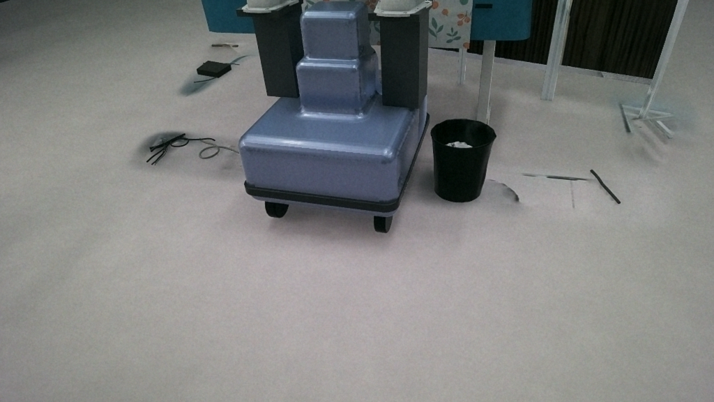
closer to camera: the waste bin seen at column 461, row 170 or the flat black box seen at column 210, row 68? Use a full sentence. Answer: Between the waste bin seen at column 461, row 170 and the flat black box seen at column 210, row 68, the one more in the foreground is the waste bin.
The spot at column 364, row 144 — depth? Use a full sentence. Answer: In camera coordinates, the spot at column 364, row 144 has a depth of 1.52m.
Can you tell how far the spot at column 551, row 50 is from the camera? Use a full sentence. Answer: Measured from the camera, the spot at column 551, row 50 is 2.46m away.
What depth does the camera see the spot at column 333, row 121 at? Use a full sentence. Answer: The estimated depth of the spot at column 333, row 121 from the camera is 1.67m.
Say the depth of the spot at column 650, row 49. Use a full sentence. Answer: The estimated depth of the spot at column 650, row 49 from the camera is 2.21m.
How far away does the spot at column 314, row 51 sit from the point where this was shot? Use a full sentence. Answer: The camera is separated from the spot at column 314, row 51 by 1.63m.
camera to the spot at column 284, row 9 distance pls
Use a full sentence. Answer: The distance between the lens and the spot at column 284, row 9 is 1.64m.
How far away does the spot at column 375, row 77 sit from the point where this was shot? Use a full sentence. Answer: The spot at column 375, row 77 has a depth from the camera of 1.81m.
